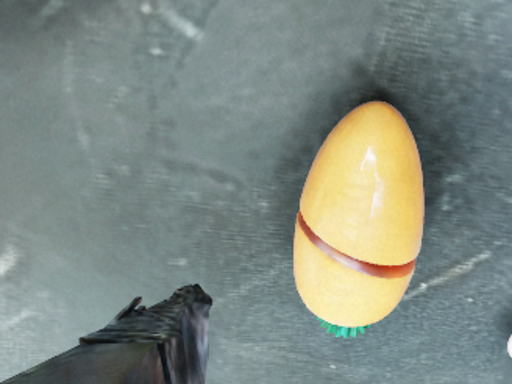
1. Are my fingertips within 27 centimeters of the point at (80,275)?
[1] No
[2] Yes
[2] Yes
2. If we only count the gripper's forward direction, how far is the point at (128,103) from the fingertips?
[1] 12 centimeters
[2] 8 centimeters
[2] 8 centimeters
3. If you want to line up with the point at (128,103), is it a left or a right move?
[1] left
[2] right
[1] left
